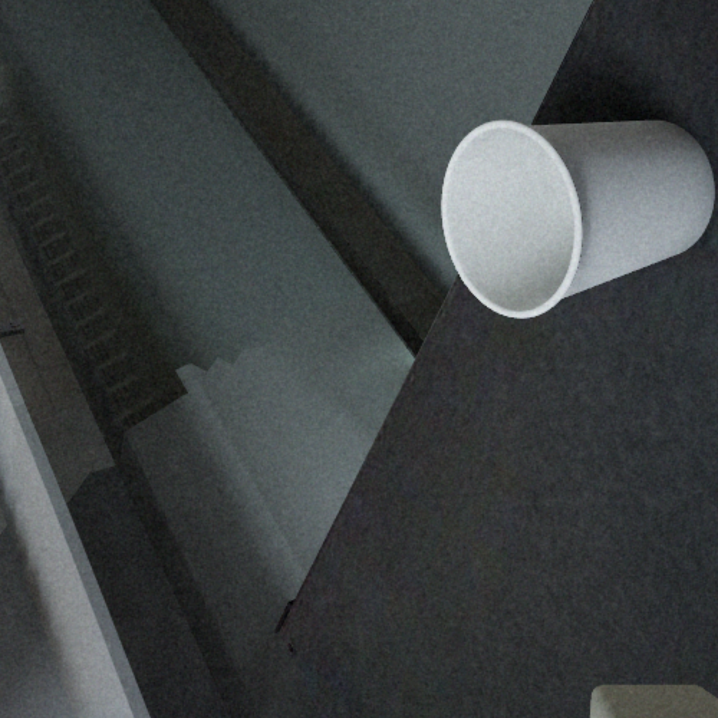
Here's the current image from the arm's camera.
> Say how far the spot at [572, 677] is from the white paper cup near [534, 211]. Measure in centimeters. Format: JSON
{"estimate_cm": 29.3}
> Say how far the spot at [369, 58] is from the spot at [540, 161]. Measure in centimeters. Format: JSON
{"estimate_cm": 155.6}
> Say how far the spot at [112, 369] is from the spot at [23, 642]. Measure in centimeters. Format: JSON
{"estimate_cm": 41.1}
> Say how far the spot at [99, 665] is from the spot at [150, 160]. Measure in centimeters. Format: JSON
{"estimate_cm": 100.7}
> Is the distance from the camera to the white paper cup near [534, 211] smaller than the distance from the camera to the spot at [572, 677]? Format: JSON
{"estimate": true}
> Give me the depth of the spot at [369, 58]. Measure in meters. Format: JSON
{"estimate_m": 1.892}
